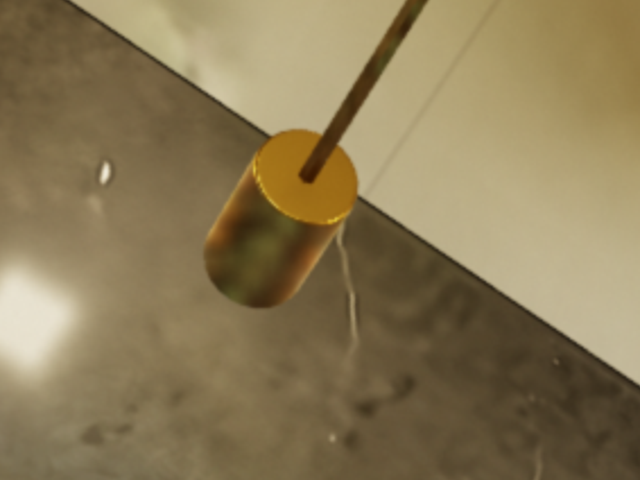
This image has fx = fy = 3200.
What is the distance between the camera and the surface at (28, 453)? 1.96 m
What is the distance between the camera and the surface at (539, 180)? 3.24 m
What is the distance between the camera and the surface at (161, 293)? 2.04 m
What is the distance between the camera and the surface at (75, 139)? 2.07 m
